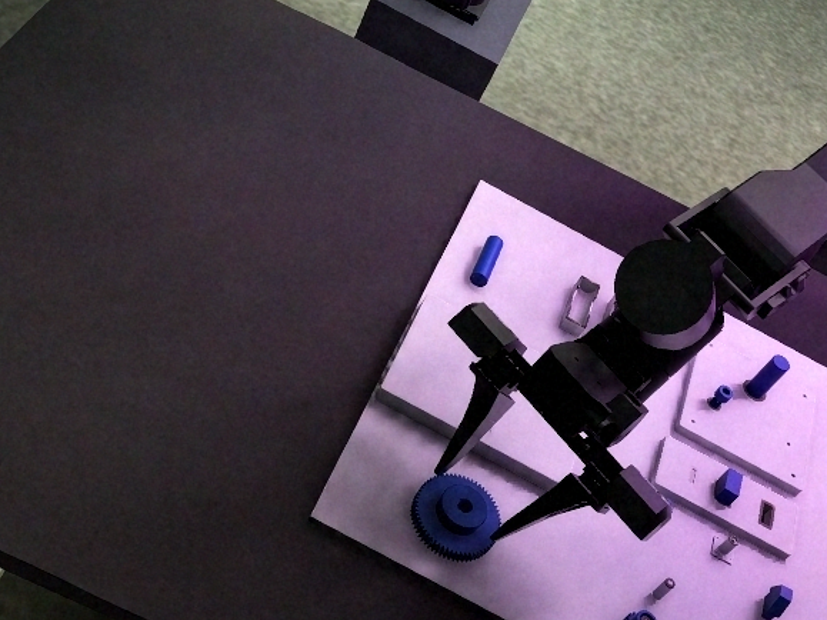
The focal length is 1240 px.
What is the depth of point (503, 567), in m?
0.832
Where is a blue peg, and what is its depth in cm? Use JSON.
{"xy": [777, 363], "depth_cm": 99.1}
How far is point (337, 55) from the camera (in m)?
1.123
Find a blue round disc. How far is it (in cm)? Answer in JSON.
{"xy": [439, 513], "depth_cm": 82.4}
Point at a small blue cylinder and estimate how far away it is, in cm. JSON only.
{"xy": [489, 259], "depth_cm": 99.5}
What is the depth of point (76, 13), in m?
1.030
